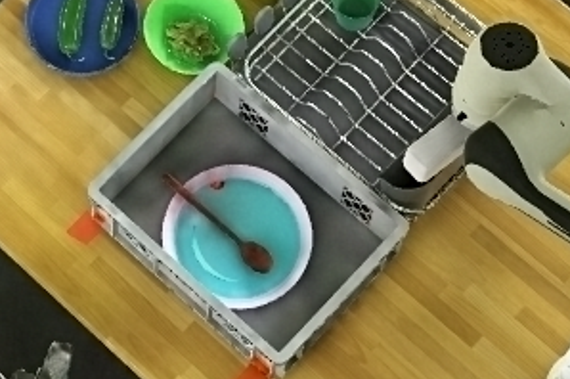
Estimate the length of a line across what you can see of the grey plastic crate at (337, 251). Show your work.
Real size ≈ 40.4 cm
Opposite edges: (146, 126), (347, 307)
Size in pixels = √((347 - 146)² + (307 - 126)²) = 270 px
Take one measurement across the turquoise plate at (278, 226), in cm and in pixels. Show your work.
Real size ≈ 22.8 cm
Opposite edges: (186, 182), (297, 281)
Size in pixels = √((297 - 186)² + (281 - 182)²) = 149 px
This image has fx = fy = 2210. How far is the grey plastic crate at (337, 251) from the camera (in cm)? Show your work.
Depth = focal length × real size / size in pixels = 2210 × 40.4 / 270 = 330.7 cm
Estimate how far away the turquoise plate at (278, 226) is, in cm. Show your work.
Depth = focal length × real size / size in pixels = 2210 × 22.8 / 149 = 338.2 cm
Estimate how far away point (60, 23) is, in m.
3.56
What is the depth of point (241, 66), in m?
3.51
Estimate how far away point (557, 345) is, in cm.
331.8
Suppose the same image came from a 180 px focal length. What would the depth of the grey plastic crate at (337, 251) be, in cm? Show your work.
Depth = focal length × real size / size in pixels = 180 × 40.4 / 270 = 26.9 cm
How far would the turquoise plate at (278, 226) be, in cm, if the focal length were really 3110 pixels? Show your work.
Depth = focal length × real size / size in pixels = 3110 × 22.8 / 149 = 475.9 cm
